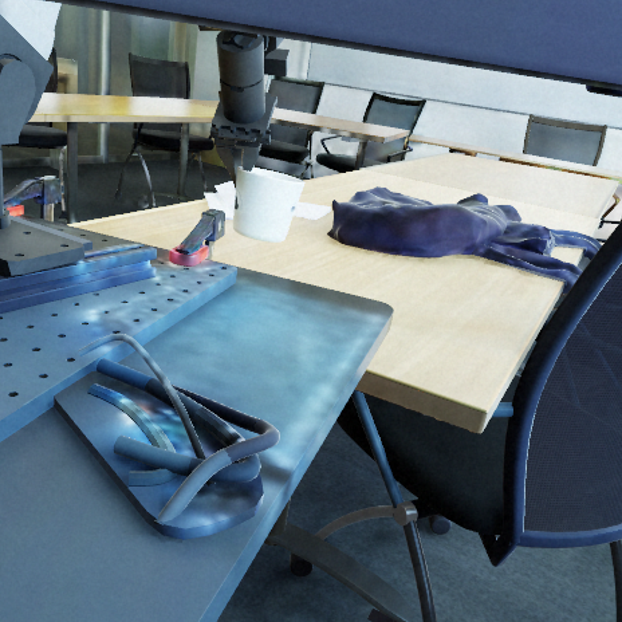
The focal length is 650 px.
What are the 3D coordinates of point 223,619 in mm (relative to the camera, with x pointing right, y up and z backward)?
(-176, -620, -1271)

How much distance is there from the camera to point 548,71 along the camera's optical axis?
0.532 feet

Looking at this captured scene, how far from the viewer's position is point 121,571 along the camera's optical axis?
0.257 meters

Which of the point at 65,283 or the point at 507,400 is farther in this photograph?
the point at 507,400

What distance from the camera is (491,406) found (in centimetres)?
69.5

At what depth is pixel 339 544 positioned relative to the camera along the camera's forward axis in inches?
60.49

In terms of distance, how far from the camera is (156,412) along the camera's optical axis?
361 mm

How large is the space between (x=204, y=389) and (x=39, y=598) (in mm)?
184

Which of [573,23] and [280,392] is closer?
[573,23]

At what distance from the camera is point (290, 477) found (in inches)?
13.23

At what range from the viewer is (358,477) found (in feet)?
5.938

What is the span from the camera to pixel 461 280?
1122mm

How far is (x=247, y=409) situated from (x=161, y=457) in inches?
3.70

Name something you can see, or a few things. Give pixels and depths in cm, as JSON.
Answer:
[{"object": "dark blue jacket", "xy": [385, 221], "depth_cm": 122.2}]

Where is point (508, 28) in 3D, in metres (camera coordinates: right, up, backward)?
(0.044, 0.064, -0.152)

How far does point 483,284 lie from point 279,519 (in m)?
0.604

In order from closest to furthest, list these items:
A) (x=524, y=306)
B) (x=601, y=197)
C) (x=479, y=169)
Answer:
(x=524, y=306) → (x=601, y=197) → (x=479, y=169)

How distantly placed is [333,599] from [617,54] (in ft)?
4.533
